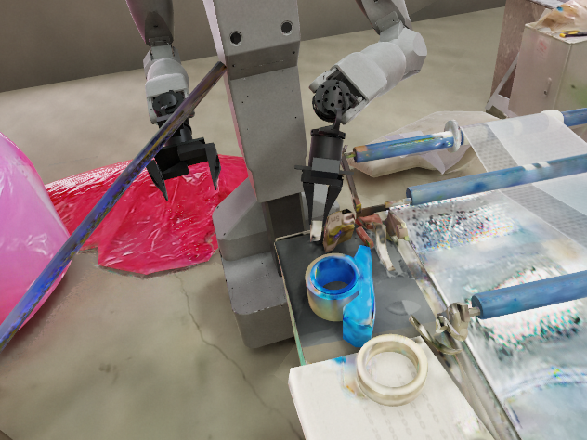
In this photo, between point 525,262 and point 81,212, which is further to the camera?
point 81,212

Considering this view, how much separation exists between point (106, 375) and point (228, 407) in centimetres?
50.3

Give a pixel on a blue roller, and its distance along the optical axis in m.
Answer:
(451, 190), 0.809 m

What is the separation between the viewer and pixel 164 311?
1818mm

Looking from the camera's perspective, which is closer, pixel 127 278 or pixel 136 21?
pixel 136 21

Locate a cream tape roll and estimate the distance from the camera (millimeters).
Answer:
(420, 365), 598 millimeters

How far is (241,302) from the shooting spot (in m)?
1.48

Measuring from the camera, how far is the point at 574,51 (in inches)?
67.39

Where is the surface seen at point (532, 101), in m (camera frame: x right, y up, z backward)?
(1.088, 0.539, -1.976)

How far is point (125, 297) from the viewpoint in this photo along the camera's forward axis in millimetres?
1910

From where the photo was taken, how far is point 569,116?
3.273 feet

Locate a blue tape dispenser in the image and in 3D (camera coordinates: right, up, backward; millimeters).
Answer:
(338,304), at (72, -136, -694)

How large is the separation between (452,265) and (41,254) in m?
1.68

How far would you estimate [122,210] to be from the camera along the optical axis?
7.347 feet

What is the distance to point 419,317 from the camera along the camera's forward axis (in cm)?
70.2

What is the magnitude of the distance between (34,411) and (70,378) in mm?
146

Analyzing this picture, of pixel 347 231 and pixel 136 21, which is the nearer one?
pixel 347 231

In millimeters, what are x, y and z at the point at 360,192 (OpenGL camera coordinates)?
(360, 146, -2319)

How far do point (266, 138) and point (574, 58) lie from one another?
1370mm

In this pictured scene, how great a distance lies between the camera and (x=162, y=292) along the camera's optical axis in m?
1.91
